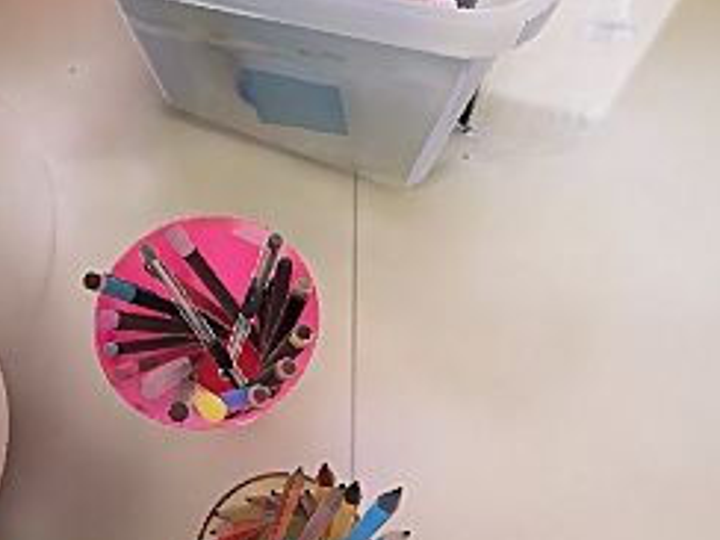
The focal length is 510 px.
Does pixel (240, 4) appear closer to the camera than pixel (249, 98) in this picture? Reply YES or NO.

YES

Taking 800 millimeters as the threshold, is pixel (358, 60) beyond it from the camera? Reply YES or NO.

NO

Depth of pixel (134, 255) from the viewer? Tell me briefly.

By my estimate, pixel (134, 255) is 260 millimeters from the camera.

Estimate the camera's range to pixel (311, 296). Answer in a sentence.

Relative to the camera, pixel (311, 296) sits at a depth of 264 millimeters.

